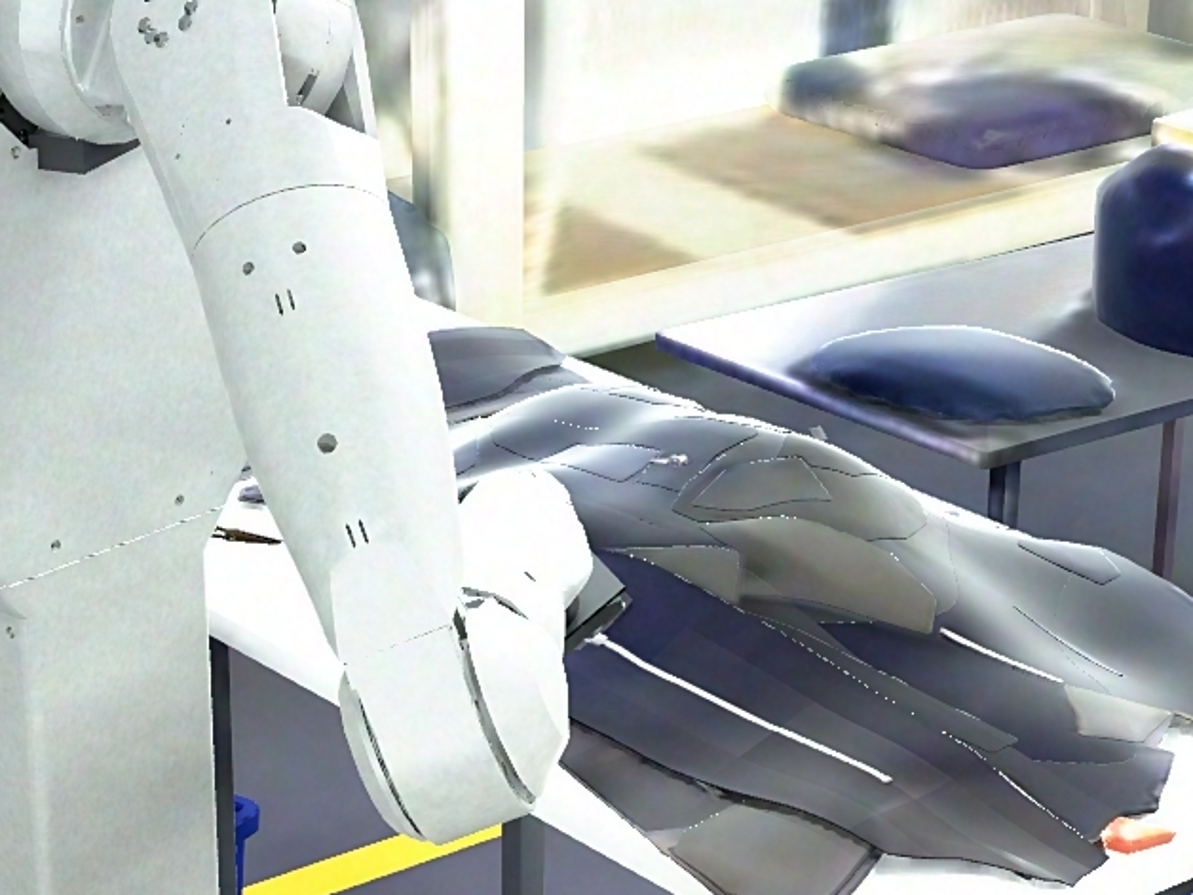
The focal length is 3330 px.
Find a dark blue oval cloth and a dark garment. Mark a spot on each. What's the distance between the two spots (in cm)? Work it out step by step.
Dark blue oval cloth: at (1049, 384), depth ≈ 386.6 cm
Dark garment: at (728, 726), depth ≈ 238.0 cm
Offset in the image plane ≈ 54.4 cm
Depth offset = 386.6 − 238.0 = 148.6 cm
Distance = √(offset in the image plane² + depth offset²) = √(54.4² + 148.6²) = 158.2 cm
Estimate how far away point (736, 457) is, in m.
2.616
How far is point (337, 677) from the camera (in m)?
2.521
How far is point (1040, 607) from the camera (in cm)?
257.2
